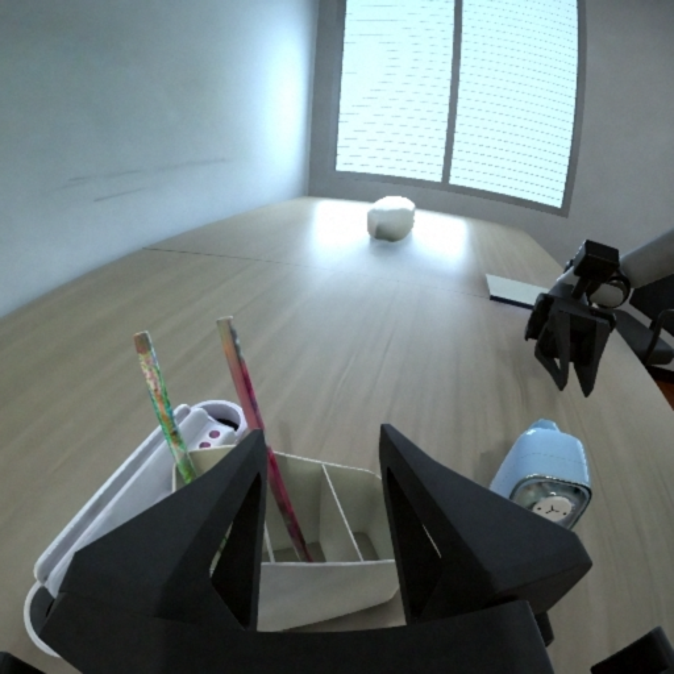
The green pencil at [145, 342] appears at a camera distance of 5 inches.
The estimated depth of the pink pencil at [281, 498] from the camera is 6 inches.
Seen from the camera, of the spot at [395, 444] and the white notebook at [511, 294] the further one is the white notebook at [511, 294].
